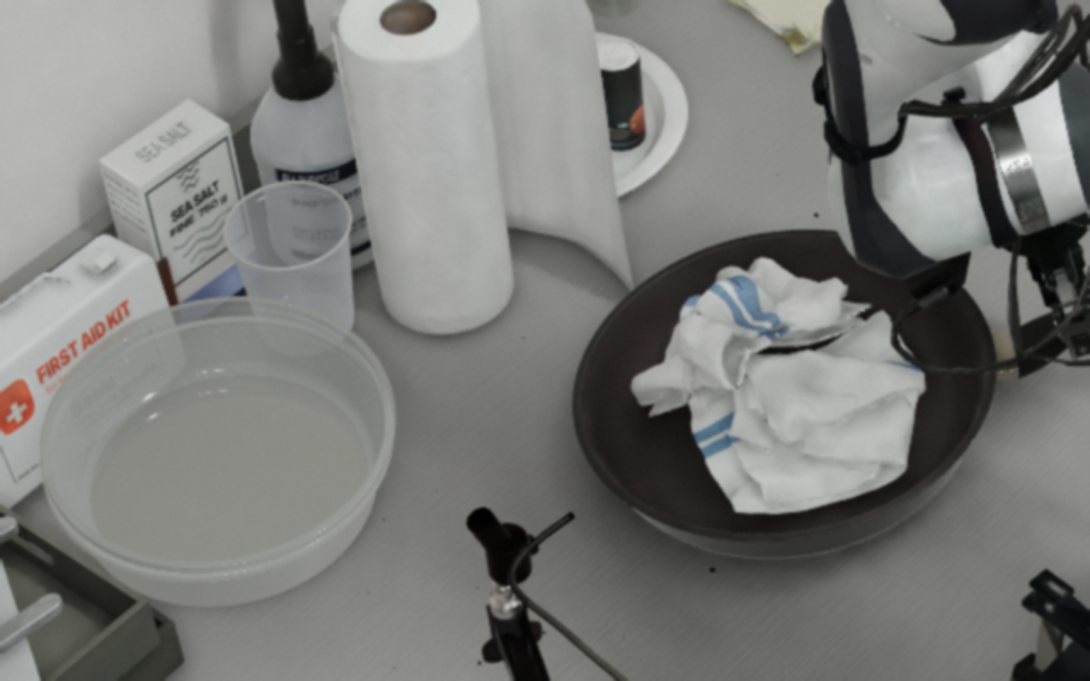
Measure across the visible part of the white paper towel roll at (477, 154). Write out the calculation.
True size ≈ 19.3 cm
Edges: (357, 172), (609, 135)
Size in pixels = sqrt((609 - 357)^2 + (172 - 135)^2) = 255 px
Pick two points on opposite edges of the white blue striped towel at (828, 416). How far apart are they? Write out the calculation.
True size ≈ 16.8 cm
Edges: (703, 457), (924, 385)
Size in pixels = sqrt((924 - 703)^2 + (457 - 385)^2) = 232 px
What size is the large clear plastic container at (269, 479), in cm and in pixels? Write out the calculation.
True size ≈ 26.0 cm
Edges: (40, 452), (391, 452)
Size in pixels = 391 - 40 = 351 px
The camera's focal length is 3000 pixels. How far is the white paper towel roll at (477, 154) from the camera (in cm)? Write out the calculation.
Depth = focal length * true size / size in pixels = 3000 * 19.3 / 255 = 227.1 cm
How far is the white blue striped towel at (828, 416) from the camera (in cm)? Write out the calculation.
Depth = focal length * true size / size in pixels = 3000 * 16.8 / 232 = 217.2 cm
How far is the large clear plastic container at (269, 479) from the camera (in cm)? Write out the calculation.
Depth = focal length * true size / size in pixels = 3000 * 26.0 / 351 = 222.2 cm
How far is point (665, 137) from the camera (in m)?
2.478
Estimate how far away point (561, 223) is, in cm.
241.6
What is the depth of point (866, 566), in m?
2.162
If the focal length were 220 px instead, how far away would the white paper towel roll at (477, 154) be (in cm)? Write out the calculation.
Depth = focal length * true size / size in pixels = 220 * 19.3 / 255 = 16.7 cm
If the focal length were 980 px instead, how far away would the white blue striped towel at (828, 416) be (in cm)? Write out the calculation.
Depth = focal length * true size / size in pixels = 980 * 16.8 / 232 = 71.0 cm
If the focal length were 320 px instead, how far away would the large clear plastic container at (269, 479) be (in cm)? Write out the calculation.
Depth = focal length * true size / size in pixels = 320 * 26.0 / 351 = 23.7 cm
